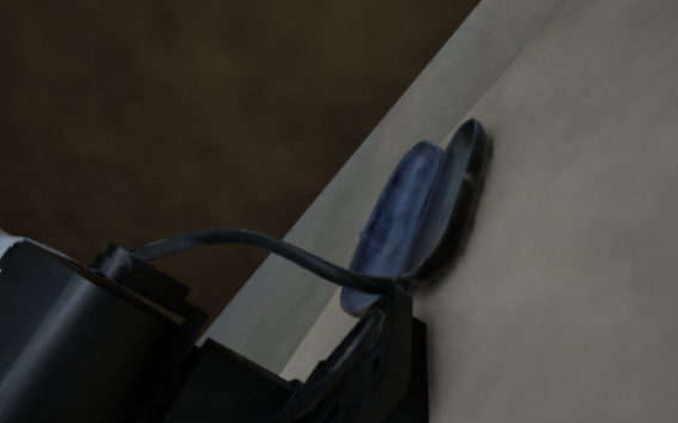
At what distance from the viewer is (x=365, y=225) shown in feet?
1.350

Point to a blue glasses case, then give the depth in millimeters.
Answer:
(435, 201), 353 millimeters

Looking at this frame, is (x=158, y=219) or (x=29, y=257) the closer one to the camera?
(x=29, y=257)

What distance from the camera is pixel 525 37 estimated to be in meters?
0.424

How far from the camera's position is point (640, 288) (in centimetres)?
16.5

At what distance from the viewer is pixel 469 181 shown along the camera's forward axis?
31.4 centimetres

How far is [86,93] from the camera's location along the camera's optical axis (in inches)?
43.02

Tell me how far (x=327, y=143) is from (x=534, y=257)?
0.749 meters

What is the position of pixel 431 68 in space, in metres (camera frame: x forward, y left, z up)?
(0.733, -0.114, 0.178)

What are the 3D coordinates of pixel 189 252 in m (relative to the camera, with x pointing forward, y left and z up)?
(1.411, 0.355, -0.098)

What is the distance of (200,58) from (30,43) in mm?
355

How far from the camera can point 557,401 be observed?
169 mm

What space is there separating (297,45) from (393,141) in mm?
248

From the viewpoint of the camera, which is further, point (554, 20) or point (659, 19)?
point (554, 20)

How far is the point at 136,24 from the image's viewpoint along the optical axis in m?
0.915

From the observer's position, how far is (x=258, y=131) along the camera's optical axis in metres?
0.997

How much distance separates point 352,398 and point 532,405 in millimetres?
83

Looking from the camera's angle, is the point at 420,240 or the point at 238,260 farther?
the point at 238,260
